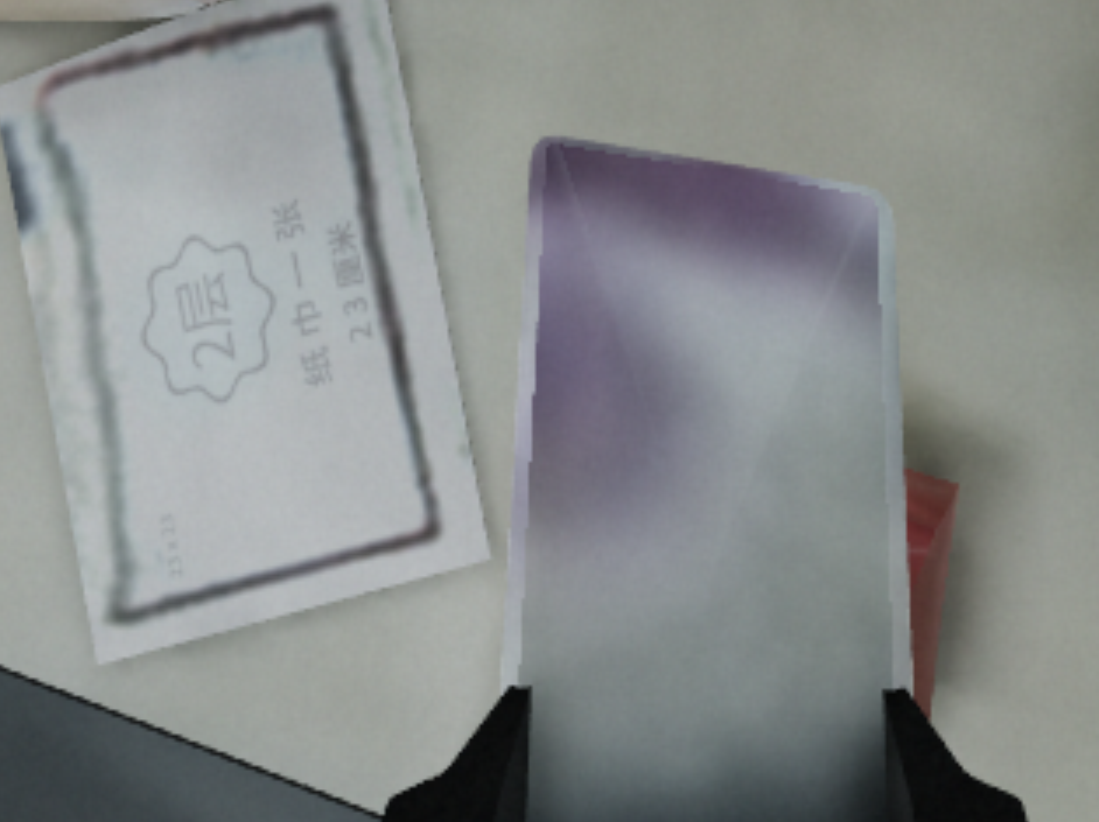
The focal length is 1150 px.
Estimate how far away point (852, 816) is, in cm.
14.8
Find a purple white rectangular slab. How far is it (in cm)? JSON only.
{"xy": [778, 543], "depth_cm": 15.8}
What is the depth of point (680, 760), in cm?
15.0
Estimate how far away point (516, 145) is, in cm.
33.4
